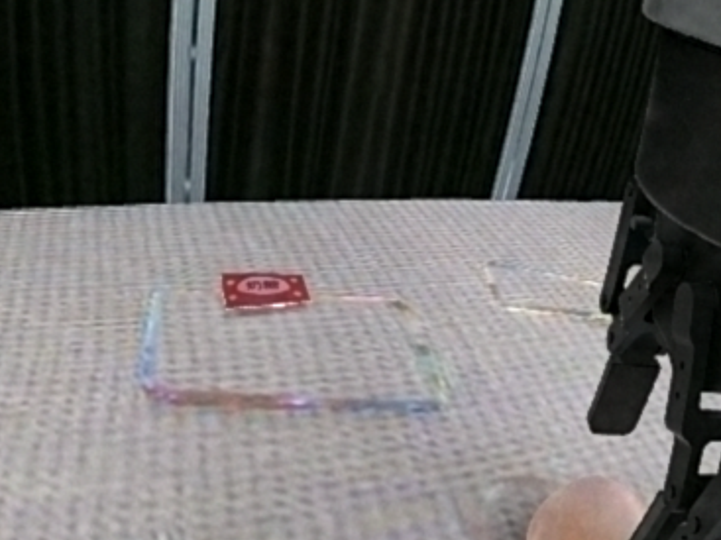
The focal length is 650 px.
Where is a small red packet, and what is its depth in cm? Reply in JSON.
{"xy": [236, 293], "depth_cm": 40.6}
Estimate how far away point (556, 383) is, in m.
0.365
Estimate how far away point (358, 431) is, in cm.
32.1
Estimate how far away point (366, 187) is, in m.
1.026
